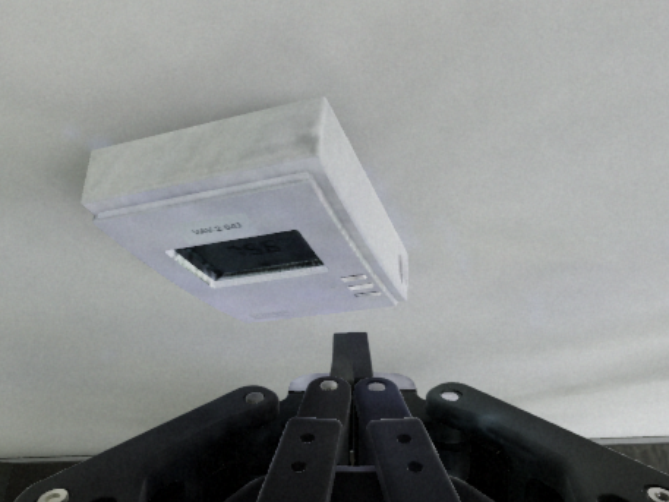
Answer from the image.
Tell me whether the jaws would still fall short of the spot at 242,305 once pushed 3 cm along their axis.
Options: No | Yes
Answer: Yes
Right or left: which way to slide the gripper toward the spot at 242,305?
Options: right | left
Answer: left
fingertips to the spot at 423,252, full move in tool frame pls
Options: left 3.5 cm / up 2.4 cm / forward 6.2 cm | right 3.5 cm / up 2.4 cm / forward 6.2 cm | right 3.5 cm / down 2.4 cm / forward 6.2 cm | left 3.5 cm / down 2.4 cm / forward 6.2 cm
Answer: right 3.5 cm / up 2.4 cm / forward 6.2 cm
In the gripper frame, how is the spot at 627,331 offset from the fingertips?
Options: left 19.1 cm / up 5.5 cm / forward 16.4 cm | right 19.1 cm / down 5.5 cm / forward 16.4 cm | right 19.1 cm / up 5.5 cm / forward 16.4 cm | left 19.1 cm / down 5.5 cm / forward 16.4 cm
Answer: right 19.1 cm / down 5.5 cm / forward 16.4 cm
